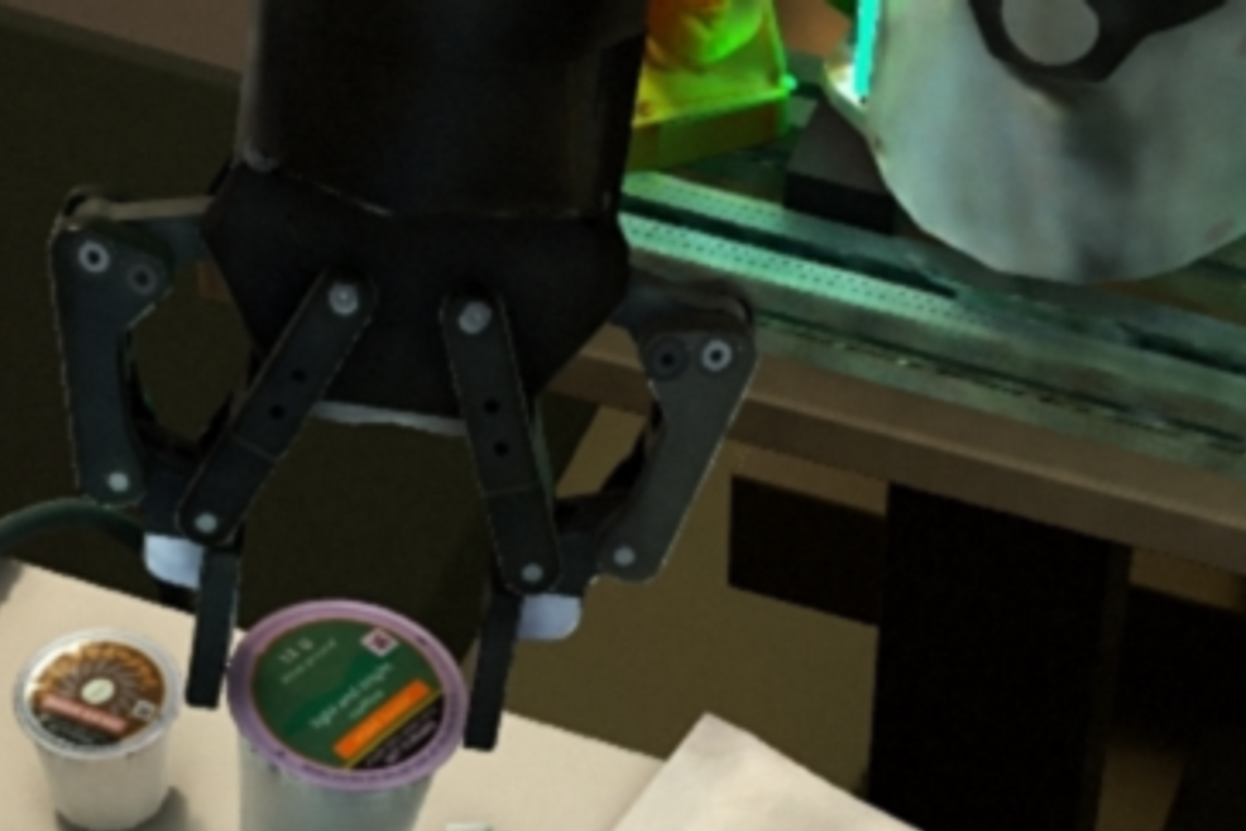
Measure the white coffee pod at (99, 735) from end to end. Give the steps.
Physical span ~ 6.0 cm
Edge pixels: (99, 629), (99, 830)
Span in the image = 830 - 629 = 201 px
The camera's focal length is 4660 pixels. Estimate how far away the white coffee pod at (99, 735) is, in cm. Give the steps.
Depth = focal length * physical span / span in the image = 4660 * 6.0 / 201 = 139.1 cm
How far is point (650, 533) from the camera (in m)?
0.931
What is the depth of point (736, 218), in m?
1.669
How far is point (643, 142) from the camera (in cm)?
166.8
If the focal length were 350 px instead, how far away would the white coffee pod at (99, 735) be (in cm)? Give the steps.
Depth = focal length * physical span / span in the image = 350 * 6.0 / 201 = 10.4 cm
